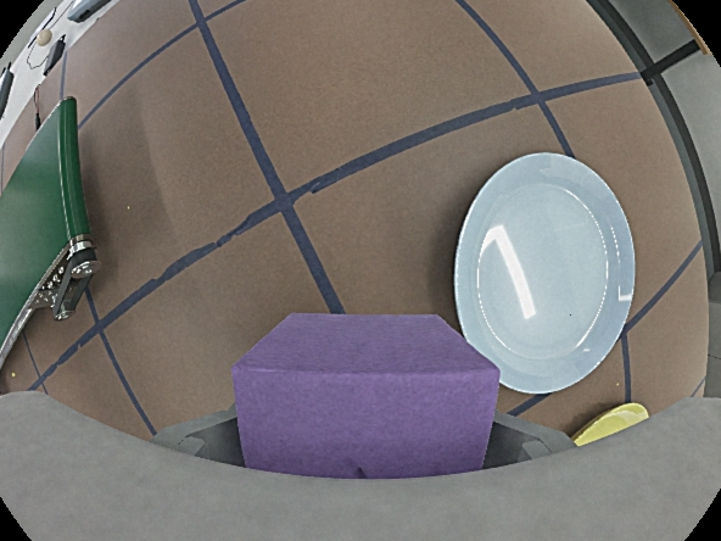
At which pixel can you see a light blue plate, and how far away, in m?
[537,280], 0.194 m

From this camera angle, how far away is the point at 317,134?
19.6 cm

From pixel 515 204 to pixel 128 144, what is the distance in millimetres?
349

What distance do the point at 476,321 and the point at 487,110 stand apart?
0.166 m

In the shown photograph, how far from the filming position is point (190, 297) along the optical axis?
0.204 meters

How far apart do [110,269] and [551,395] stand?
0.427 metres

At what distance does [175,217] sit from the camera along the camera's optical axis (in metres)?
0.201

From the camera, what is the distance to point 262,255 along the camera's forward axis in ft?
0.660

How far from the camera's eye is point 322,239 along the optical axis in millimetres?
200

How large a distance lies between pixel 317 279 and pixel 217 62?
8.68 inches

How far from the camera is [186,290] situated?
204mm

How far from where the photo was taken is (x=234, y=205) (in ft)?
0.655

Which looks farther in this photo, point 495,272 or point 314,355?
point 495,272

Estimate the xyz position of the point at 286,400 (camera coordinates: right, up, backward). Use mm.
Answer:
(-15, -27, -54)

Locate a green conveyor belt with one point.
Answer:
(45, 211)

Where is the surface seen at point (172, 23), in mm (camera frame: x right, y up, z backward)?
(-210, 280, -190)

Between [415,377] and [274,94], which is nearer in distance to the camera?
[415,377]

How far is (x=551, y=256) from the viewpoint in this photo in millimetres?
193

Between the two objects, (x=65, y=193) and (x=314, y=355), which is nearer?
(x=314, y=355)
